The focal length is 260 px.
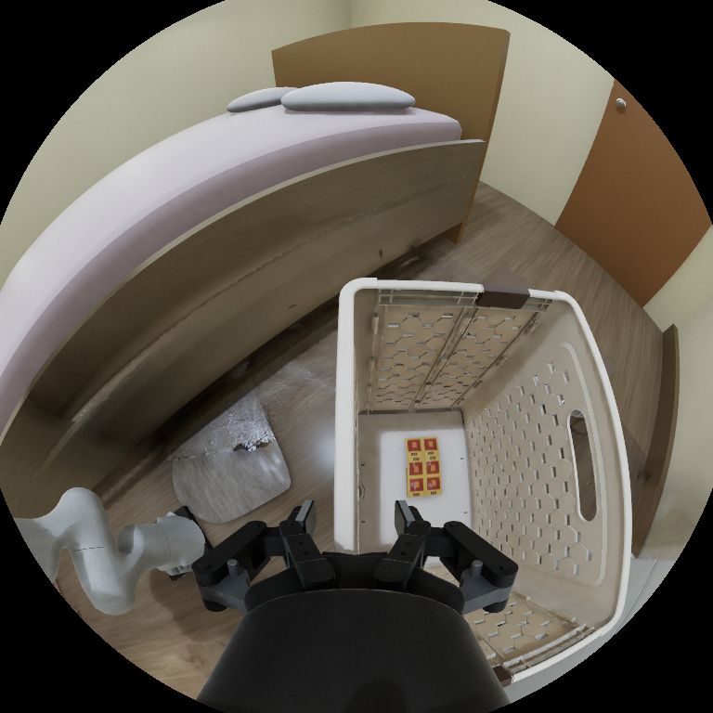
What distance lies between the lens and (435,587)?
69 mm

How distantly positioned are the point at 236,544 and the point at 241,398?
693mm

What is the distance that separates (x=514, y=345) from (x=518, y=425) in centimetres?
13.2

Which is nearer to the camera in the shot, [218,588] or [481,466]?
[218,588]

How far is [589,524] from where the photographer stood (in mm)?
168

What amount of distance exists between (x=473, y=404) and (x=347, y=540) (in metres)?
0.499

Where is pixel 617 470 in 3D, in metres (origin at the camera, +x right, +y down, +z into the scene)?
(0.267, 0.116, 0.153)

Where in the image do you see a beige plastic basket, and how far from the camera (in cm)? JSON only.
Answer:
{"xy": [360, 475], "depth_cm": 55.5}

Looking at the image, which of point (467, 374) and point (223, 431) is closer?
point (467, 374)

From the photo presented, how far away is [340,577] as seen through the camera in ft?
0.258

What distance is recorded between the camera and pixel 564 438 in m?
0.247

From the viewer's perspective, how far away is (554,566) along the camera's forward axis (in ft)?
0.643

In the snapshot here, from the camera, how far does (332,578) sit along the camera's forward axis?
0.070m

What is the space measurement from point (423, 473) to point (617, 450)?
432 mm

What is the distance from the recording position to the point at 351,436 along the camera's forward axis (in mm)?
179

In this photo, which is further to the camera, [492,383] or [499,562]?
[492,383]

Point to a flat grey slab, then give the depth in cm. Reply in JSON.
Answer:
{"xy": [222, 462], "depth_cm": 61.5}

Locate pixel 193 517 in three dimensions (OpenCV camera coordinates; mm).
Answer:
(-463, 458, 544)

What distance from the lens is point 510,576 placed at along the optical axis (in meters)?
0.064
